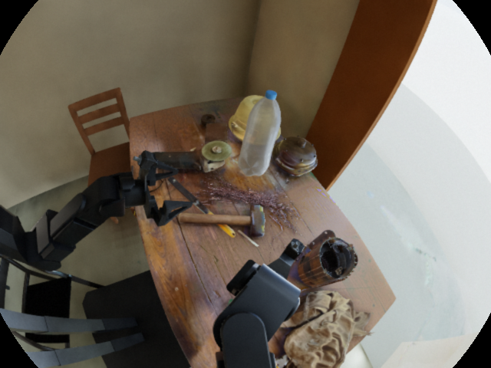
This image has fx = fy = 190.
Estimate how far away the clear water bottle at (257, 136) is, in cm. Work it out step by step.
Physical size ≈ 10.0 cm
Opposite edges: (244, 133), (275, 141)
Size in the image = √((275 - 244)² + (141 - 133)²) = 32 px
Depth = focal length × physical size / size in the image = 190 × 10.0 / 32 = 59.4 cm
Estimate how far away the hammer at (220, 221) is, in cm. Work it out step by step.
Physical size ≈ 26.1 cm
Opposite edges: (178, 221), (264, 221)
Size in the image = 264 - 178 = 86 px
Depth = focal length × physical size / size in the image = 190 × 26.1 / 86 = 57.7 cm
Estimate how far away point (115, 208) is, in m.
0.304
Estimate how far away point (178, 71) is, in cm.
121.3
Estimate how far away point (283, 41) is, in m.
0.974
